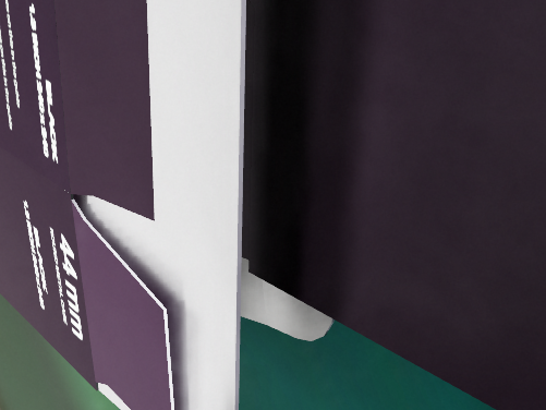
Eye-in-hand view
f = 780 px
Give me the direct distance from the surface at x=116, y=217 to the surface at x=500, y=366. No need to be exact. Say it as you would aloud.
six centimetres
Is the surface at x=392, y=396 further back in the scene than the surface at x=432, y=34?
yes
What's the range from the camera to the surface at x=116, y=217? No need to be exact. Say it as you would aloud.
twelve centimetres
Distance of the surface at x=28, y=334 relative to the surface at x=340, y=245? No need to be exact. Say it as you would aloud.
forty-five centimetres
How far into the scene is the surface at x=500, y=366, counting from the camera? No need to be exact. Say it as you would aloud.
seven centimetres
